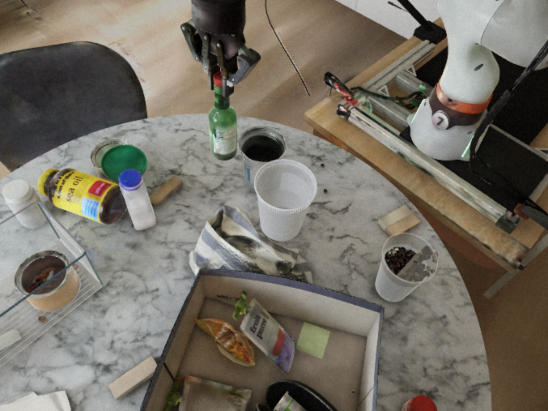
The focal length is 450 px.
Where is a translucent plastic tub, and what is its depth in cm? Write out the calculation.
Pixel: (295, 192)
Opposite edges: (263, 233), (296, 161)
Size in the image = sqrt((296 - 263)^2 + (233 - 161)^2) = 79 px
Physical size: about 16.2 cm
Distance from the camera = focal length * physical size / size in the image = 450 * 16.2 / 79 = 92.3 cm
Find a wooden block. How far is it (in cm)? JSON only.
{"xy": [168, 191], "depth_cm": 93.7}
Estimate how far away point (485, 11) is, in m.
0.808
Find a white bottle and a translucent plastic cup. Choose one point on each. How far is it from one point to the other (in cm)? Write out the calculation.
White bottle: at (137, 205), depth: about 82.0 cm
Translucent plastic cup: at (409, 274), depth: about 75.5 cm
Difference across the image: about 49.4 cm
Depth difference = 82.0 - 75.5 = 6.5 cm
Total distance = sqrt(difference across the image^2 + depth difference^2) = sqrt(49.4^2 + 6.5^2) = 49.8 cm
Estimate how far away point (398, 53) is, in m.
1.368
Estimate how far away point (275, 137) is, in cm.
93.2
